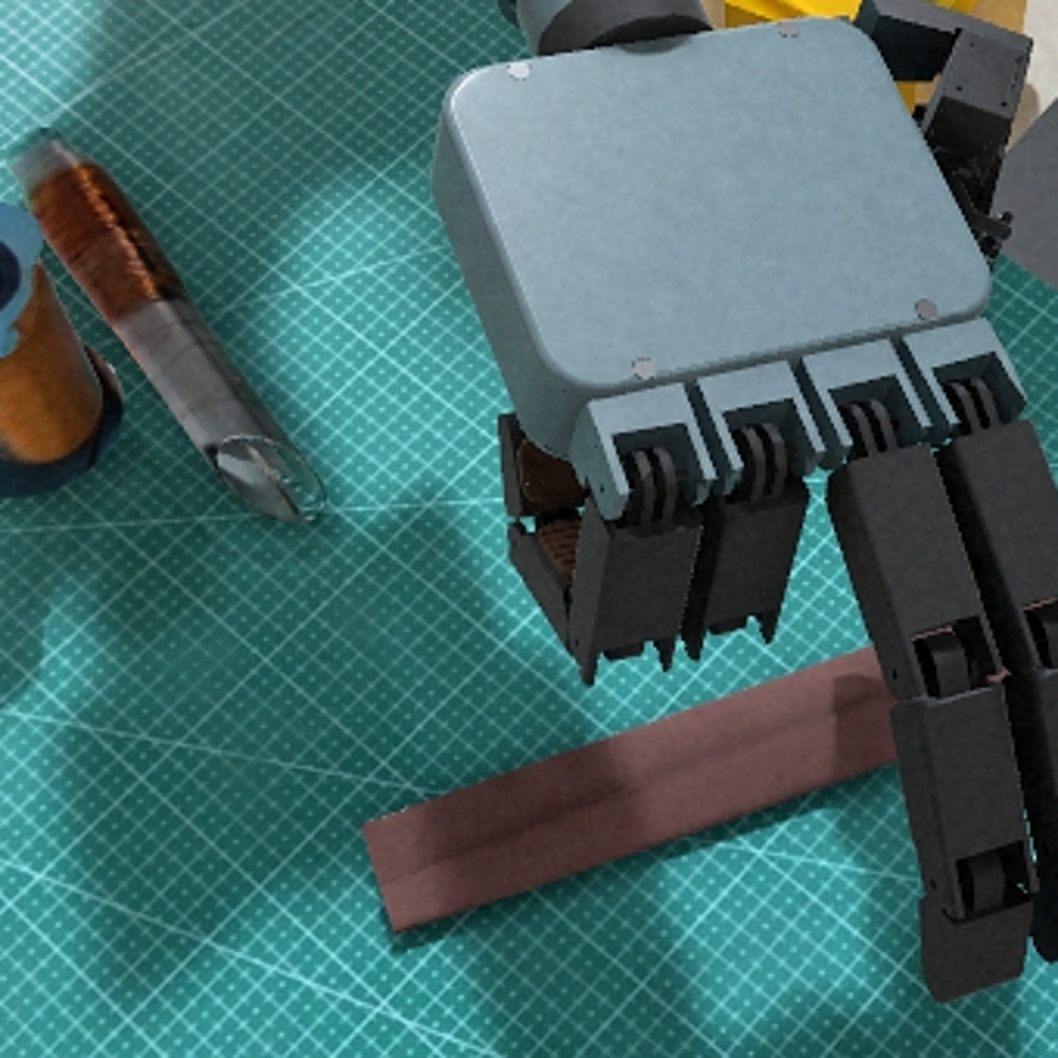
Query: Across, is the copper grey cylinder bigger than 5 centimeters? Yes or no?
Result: no
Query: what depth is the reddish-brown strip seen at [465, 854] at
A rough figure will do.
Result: 63 centimeters
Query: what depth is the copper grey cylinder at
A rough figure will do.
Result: 71 centimeters
